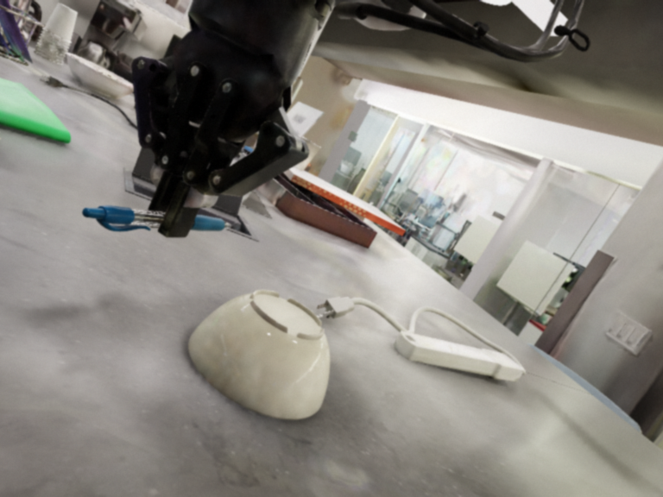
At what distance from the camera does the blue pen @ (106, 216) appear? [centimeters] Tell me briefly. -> Roughly 26.6 cm.
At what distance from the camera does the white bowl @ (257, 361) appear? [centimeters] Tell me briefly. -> Roughly 37.5 cm.
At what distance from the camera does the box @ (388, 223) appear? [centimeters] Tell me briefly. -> Roughly 152.3 cm.
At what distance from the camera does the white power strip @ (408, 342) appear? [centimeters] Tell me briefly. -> Roughly 66.1 cm.
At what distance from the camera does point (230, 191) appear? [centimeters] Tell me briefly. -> Roughly 29.6 cm.
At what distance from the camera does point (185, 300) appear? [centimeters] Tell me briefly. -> Roughly 48.7 cm.
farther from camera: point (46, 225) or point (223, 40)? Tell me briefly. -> Point (46, 225) is further.
